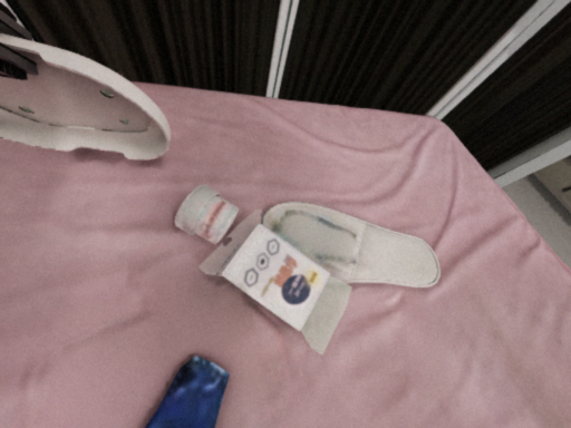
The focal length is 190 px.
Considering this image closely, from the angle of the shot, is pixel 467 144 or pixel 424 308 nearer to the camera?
pixel 424 308

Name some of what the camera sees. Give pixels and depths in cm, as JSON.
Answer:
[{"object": "white box", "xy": [243, 255], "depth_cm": 21.2}, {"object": "white bottle", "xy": [218, 210], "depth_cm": 19.5}]

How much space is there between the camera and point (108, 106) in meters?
0.166

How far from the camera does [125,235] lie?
20.5 centimetres

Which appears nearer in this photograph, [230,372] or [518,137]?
[230,372]

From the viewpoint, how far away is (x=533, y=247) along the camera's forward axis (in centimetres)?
37.4

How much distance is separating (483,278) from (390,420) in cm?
26.8

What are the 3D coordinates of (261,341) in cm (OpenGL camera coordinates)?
(-2.5, -13.1, -19.3)

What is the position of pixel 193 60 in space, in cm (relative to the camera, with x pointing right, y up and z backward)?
(-27.6, 46.0, -56.6)

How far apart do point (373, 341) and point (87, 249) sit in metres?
0.327

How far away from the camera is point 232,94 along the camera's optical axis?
0.365 meters

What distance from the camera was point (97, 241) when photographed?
0.198 meters

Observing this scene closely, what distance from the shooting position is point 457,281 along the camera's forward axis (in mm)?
292

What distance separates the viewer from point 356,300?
238 mm

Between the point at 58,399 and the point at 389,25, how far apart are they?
0.969 meters

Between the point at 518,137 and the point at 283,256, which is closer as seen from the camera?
the point at 283,256

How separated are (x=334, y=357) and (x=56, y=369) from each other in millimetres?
244

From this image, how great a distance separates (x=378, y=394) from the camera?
0.198m
